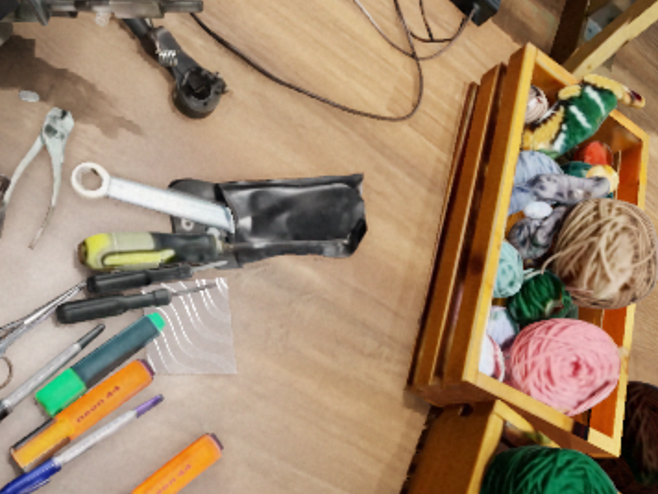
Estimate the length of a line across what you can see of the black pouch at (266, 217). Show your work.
Actual size: about 7.9 cm
Endpoints: (266, 179), (268, 258)
Size in the image = sqrt((268 - 266)^2 + (258 - 179)^2) = 79 px
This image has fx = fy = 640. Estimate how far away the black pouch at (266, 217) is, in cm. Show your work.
Distance from the camera = focal length * actual size / size in the image = 640 * 7.9 / 79 = 64.0 cm
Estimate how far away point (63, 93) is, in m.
0.561
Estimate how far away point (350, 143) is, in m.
0.707
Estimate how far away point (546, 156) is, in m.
0.713
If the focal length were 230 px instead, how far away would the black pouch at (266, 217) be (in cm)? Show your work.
Distance from the camera = focal length * actual size / size in the image = 230 * 7.9 / 79 = 23.0 cm
